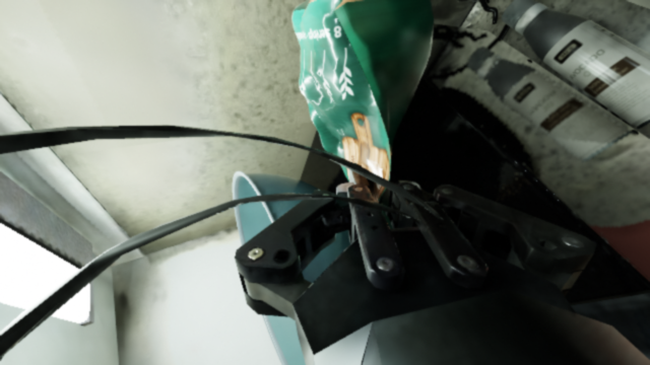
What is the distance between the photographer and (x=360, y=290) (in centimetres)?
7.4

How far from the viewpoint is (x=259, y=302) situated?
0.293 feet

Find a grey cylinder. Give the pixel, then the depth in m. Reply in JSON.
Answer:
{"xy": [583, 65], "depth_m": 0.267}

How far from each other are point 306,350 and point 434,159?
6.87 inches

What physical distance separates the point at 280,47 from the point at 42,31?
0.204 meters

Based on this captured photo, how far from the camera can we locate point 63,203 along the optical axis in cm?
31.4

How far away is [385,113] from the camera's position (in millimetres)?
115

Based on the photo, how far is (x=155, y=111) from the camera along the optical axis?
0.915 ft

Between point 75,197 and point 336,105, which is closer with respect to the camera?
point 336,105

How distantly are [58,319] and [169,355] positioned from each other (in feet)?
0.661

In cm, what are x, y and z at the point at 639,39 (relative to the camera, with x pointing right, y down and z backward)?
(34.9, -15.9, -26.2)

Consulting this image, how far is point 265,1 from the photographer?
24.4 centimetres

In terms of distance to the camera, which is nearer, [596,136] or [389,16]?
[389,16]

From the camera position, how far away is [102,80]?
0.759 ft

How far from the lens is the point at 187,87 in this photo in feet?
0.902

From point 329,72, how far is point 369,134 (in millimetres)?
41

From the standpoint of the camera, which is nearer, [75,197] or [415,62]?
[415,62]

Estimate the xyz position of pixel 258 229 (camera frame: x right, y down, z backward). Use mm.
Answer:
(-124, 88, -439)
